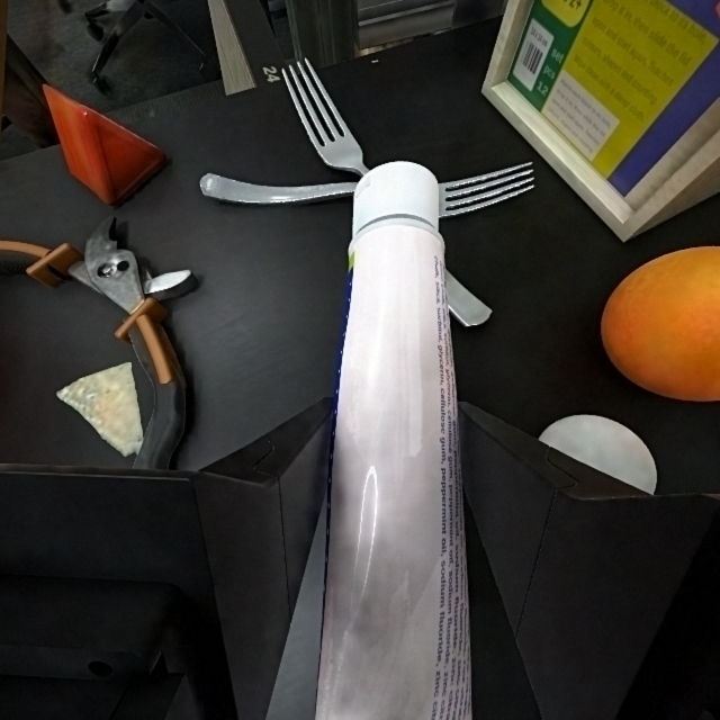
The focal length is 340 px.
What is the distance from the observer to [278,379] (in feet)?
0.559

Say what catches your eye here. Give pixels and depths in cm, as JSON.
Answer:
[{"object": "toothpaste tube", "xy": [411, 623], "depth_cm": 7.3}, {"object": "orange red wedge block", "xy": [117, 152], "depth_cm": 19.2}, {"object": "silver cutlery", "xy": [262, 194], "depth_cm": 20.3}, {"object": "fork", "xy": [344, 154], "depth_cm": 20.5}]

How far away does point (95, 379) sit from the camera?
0.569ft

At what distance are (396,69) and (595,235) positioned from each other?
7.10 inches

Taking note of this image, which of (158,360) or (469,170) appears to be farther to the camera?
(469,170)

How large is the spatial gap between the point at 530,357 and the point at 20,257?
274 millimetres

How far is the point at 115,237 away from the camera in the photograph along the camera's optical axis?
7.66 inches

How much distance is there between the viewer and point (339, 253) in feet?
0.633

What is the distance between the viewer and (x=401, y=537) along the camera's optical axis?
75mm

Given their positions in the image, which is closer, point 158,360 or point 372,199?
point 372,199

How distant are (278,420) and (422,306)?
0.101 meters

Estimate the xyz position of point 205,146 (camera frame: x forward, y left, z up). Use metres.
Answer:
(0.222, 0.102, 0.140)

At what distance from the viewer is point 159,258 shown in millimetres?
196

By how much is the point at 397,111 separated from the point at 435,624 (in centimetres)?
27.2

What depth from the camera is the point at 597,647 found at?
4.7 centimetres

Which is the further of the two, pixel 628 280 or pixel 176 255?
pixel 176 255

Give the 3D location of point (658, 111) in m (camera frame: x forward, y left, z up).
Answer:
(0.155, -0.137, 0.114)

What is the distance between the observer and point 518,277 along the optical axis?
185 millimetres
